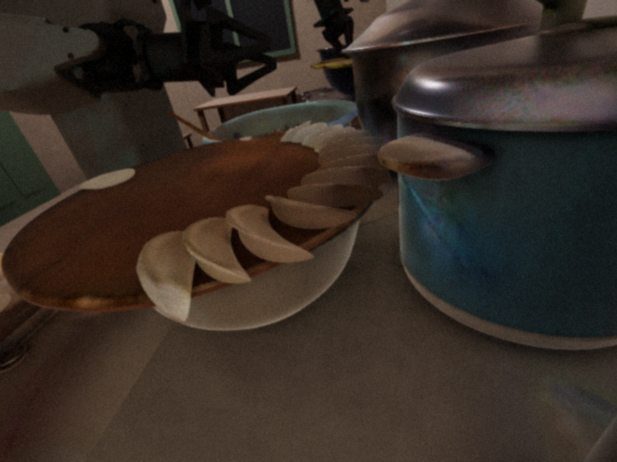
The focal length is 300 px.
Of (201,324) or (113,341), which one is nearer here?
(201,324)

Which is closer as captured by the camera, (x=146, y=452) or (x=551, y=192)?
(x=551, y=192)

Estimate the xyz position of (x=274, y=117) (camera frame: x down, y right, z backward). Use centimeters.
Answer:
(-31.1, -9.4, -82.6)

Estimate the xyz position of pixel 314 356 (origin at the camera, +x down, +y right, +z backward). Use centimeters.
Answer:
(12.0, 0.6, -28.7)

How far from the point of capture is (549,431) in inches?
8.20

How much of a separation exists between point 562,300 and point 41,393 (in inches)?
18.40

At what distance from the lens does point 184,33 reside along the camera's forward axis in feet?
1.147

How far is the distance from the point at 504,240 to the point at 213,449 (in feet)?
0.873

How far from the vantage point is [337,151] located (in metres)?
0.313

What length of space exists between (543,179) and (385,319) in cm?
19.1

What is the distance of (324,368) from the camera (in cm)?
27.5

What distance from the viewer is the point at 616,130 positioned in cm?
15.2

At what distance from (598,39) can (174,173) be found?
1.366 ft

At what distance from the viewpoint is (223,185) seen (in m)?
0.334

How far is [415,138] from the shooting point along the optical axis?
216 mm

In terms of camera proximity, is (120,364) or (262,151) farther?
(262,151)

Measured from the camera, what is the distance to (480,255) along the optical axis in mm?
228
